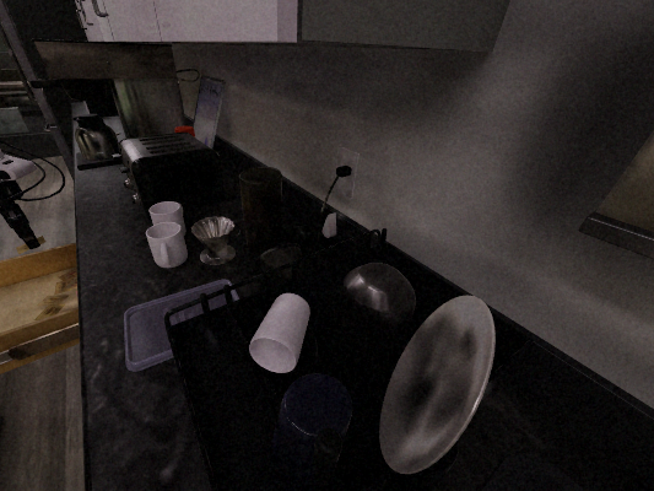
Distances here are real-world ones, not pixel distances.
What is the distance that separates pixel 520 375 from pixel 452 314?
331 millimetres

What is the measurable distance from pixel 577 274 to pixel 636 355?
0.112m

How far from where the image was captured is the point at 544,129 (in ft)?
1.254

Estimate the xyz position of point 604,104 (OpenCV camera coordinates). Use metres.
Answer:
(0.300, -0.154, 0.337)

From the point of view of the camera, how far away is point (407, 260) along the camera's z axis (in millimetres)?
555

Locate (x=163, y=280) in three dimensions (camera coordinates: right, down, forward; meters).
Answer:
(-0.383, 0.081, 0.616)

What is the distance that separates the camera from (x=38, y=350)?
0.590 m

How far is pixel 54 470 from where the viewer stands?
0.954 metres

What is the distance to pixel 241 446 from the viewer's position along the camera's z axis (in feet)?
0.945

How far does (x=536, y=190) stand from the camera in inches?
16.07

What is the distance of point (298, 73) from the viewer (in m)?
0.715

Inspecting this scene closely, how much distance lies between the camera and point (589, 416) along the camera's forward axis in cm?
42.6

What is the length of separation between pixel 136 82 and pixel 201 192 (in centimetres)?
65.6

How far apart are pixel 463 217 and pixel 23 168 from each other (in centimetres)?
89.1

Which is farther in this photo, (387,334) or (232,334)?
(387,334)

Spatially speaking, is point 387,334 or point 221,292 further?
point 387,334

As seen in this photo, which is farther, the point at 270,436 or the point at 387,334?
the point at 387,334
